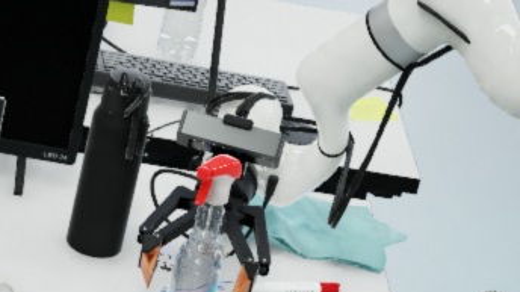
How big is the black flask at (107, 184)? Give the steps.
Actual size ≈ 26.3 cm
Edge pixels: (92, 257), (133, 69)
Apparent size = √((133 − 92)² + (257 − 69)²) = 192 px
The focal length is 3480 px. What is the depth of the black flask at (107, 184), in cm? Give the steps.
Depth = focal length × actual size ÷ apparent size = 3480 × 26.3 ÷ 192 = 476.7 cm
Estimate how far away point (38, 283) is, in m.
4.586
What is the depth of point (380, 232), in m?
4.873
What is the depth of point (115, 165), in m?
4.617
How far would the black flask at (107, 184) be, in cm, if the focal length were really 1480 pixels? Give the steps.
Depth = focal length × actual size ÷ apparent size = 1480 × 26.3 ÷ 192 = 202.7 cm
